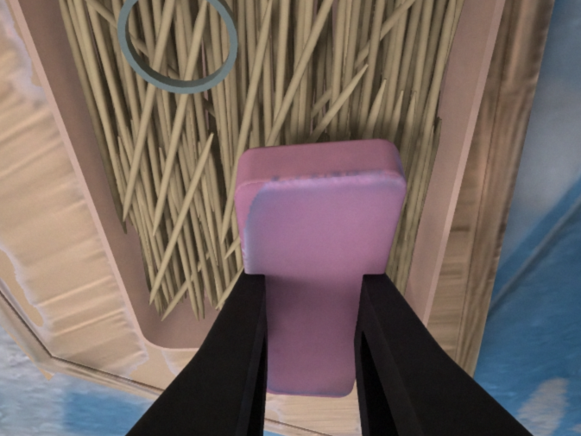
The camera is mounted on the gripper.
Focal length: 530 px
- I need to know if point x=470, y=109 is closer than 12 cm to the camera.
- yes
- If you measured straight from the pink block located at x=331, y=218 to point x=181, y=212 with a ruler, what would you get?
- The pink block located at x=331, y=218 and point x=181, y=212 sit about 4.7 cm from each other.
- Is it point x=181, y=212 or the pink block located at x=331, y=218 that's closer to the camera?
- Comparing point x=181, y=212 with the pink block located at x=331, y=218, the nearer to the camera is the pink block located at x=331, y=218.
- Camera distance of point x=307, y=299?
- The z-distance from the camera to point x=307, y=299 is 10.2 cm.
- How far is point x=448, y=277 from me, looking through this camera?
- Point x=448, y=277 has a depth from the camera of 16.2 cm.
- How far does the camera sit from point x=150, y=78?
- Point x=150, y=78 is at a depth of 9.7 cm.
